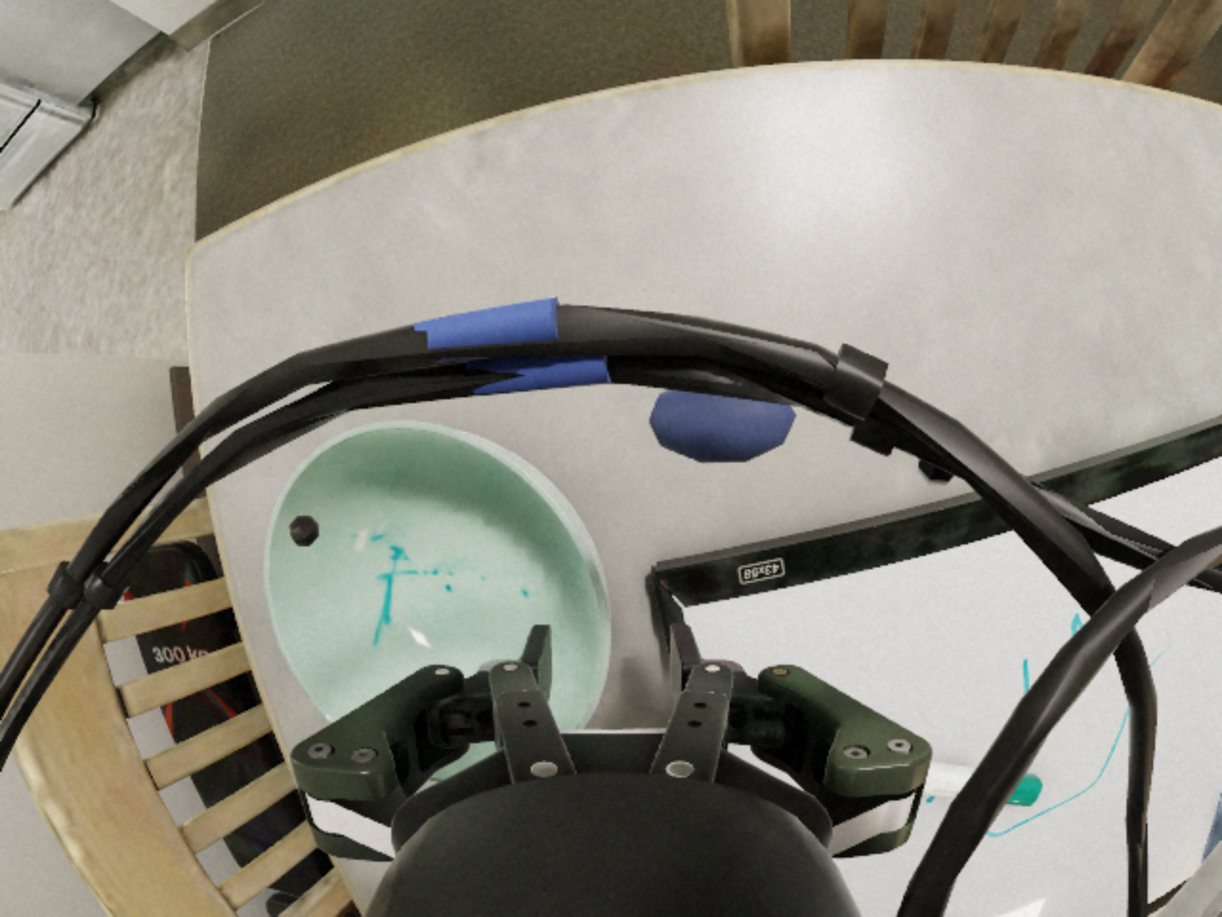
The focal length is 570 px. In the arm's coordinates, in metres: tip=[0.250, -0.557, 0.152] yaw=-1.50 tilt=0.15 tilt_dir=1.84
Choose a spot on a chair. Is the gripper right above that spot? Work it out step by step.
Chair: at (69, 791)
Where the gripper would land: (632, 590)
Error right in the image: about -0.382 m
Error up in the image: about -0.167 m
Image right, in the arm's axes = (cos(yaw), sin(yaw)) = (cos(-1.50), sin(-1.50)) = (0.071, -0.997)
Image up, in the arm's axes = (-sin(yaw), cos(yaw)) = (0.997, 0.071)
Move = error right * image right + error up * image up = -0.382 * (0.071, -0.997) + (-0.167) * (0.997, 0.071) = (-0.194, 0.369) m
Goal = tip + move = (0.250, -0.557) + (-0.194, 0.369) = (0.056, -0.188) m
Distance to move = sqrt((-0.194)^2 + 0.369^2) = 0.417 m
Lined up (within 0.02 m)? 0.417 >= 0.02, so no
